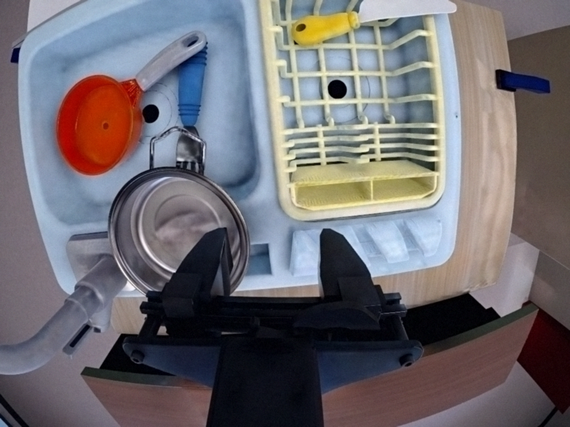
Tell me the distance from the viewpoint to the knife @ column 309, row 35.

7.3 in

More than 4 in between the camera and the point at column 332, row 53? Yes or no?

yes

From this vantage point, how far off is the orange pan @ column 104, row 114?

8.4 in

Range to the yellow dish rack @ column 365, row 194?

7.9 in

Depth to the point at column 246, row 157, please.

9.5 in

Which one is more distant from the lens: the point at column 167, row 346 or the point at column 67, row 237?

the point at column 67, row 237

